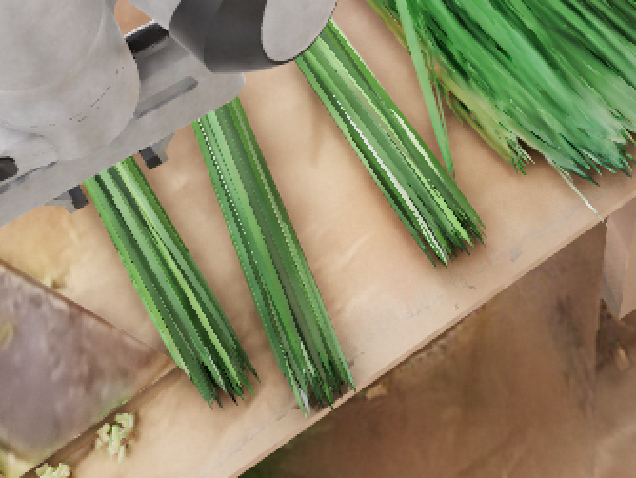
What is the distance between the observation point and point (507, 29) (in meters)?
1.061

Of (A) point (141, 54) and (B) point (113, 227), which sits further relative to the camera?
(B) point (113, 227)

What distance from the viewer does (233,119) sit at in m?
1.064

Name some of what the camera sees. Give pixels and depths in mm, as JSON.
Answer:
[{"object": "cleaver knife", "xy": [31, 395], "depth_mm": 1021}]

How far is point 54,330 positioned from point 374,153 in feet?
0.789

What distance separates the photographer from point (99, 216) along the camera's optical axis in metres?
1.064

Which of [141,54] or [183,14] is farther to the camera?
[141,54]

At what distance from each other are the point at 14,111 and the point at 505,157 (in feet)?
1.145

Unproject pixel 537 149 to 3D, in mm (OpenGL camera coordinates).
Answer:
(144, 58, -1042)

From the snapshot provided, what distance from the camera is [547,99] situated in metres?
1.047

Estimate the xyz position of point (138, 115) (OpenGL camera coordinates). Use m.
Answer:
(-0.108, 0.074, -0.950)

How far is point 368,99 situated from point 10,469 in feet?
1.105

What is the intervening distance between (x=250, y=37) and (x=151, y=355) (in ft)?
0.991

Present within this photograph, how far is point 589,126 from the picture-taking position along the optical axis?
1034 millimetres

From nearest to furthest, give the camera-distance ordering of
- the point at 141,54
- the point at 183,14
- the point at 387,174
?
the point at 183,14
the point at 141,54
the point at 387,174

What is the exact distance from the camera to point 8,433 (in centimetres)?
101.3

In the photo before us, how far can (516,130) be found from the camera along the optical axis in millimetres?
1049

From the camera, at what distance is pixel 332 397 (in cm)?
99.9
